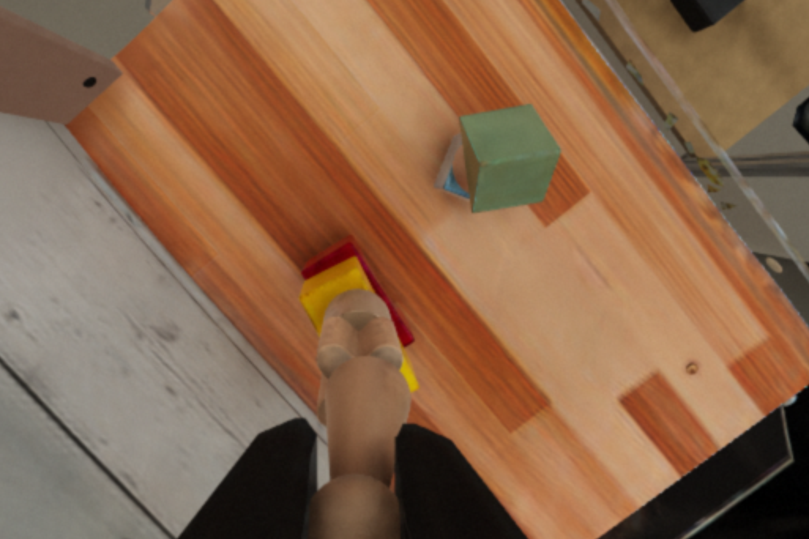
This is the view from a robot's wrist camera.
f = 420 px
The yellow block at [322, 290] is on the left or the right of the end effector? left
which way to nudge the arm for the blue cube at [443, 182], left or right right
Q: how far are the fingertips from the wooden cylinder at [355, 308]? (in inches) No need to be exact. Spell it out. three inches
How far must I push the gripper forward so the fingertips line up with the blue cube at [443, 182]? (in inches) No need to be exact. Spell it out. five inches
